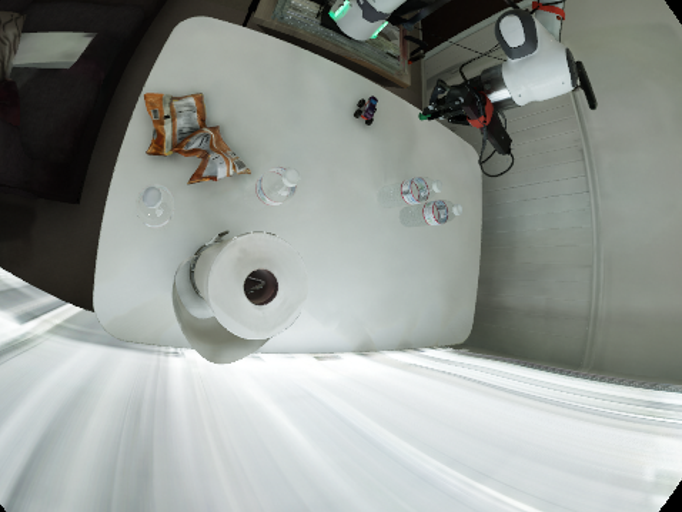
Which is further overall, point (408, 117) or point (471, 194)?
point (471, 194)

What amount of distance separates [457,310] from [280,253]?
0.836 metres

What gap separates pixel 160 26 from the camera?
98.4cm

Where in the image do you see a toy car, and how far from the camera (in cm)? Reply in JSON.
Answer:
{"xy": [370, 107], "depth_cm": 70.5}

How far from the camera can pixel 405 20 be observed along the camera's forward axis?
84.5cm

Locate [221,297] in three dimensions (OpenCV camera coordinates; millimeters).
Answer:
(-126, 44, 285)

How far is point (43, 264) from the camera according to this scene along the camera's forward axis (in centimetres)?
77.0

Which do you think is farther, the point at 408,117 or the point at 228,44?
the point at 408,117

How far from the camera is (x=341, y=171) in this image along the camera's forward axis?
2.329ft

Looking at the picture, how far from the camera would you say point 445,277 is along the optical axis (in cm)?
93.0

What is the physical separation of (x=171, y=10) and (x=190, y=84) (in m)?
1.290

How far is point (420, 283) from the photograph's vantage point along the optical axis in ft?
2.819

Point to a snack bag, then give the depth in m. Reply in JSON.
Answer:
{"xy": [211, 161], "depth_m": 0.482}

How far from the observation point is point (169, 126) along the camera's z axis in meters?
0.452

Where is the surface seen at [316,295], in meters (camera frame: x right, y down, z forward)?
(-0.058, 0.094, 0.669)

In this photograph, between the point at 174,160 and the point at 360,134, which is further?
the point at 360,134

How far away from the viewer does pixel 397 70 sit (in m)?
0.862

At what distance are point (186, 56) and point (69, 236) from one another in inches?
38.33

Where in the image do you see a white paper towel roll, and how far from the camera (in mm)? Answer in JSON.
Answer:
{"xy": [243, 314], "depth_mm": 298}

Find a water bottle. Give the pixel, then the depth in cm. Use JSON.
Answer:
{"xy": [160, 217], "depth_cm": 35.3}

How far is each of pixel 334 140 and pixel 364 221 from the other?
22.7cm
